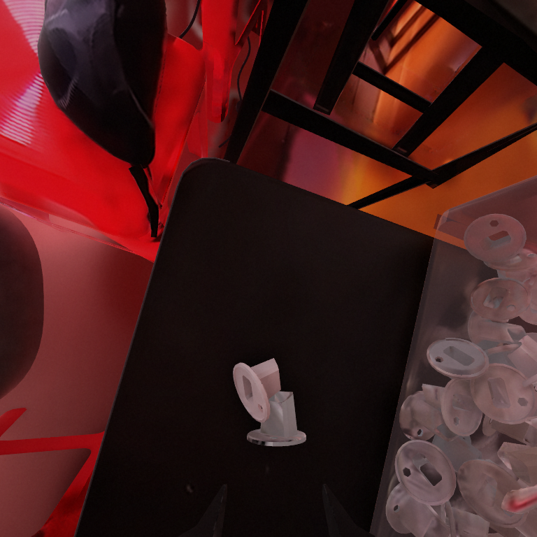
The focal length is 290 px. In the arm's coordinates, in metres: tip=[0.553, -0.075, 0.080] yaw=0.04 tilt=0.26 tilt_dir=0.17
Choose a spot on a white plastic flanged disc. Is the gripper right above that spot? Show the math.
White plastic flanged disc: pixel (256, 387)
Spot straight below the gripper: (255, 438)
Offset right in the picture ≈ -0.005 m
Offset up in the picture ≈ 0.043 m
Picture right, in the arm's axes = (cos(yaw), sin(yaw)) = (cos(0.04), sin(0.04)) = (0.999, 0.040)
Picture up, in the arm's axes = (-sin(yaw), cos(yaw)) = (-0.040, 0.999)
Move = offset right × picture right + offset up × picture up = -0.005 × (0.999, 0.040) + 0.043 × (-0.040, 0.999) = (-0.007, 0.043) m
Target = tip + move = (0.553, -0.075) + (-0.007, 0.043) = (0.546, -0.032) m
Length of the move = √((-0.007)² + 0.043²) = 0.044 m
Lined up (within 0.02 m)? 0.044 ≥ 0.02, so no
